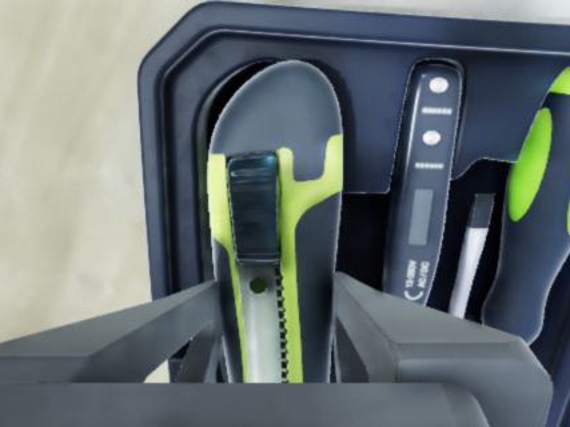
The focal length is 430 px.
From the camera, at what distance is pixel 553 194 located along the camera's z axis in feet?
0.402

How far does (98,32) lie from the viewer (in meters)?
0.145

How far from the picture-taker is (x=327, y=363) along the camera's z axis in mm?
133

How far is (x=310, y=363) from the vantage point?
130 millimetres

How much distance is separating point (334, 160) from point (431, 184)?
0.116 ft

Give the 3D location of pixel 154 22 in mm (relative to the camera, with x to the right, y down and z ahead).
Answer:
(-42, -62, 143)

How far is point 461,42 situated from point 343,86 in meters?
0.032

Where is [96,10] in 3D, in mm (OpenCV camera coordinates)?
(-60, -66, 142)

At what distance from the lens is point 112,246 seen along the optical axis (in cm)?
17.5

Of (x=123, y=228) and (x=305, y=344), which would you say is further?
(x=123, y=228)

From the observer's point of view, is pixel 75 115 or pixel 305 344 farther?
pixel 75 115

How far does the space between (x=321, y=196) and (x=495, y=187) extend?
0.074 m

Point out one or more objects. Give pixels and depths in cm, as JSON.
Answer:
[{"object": "green handled screwdriver", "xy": [474, 226], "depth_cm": 13.5}]

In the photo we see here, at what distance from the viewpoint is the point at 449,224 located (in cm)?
15.4

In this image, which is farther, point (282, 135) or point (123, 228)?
point (123, 228)

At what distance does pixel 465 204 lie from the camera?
5.95 inches

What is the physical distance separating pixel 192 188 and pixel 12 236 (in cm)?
9.2

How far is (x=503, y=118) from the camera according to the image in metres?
0.120
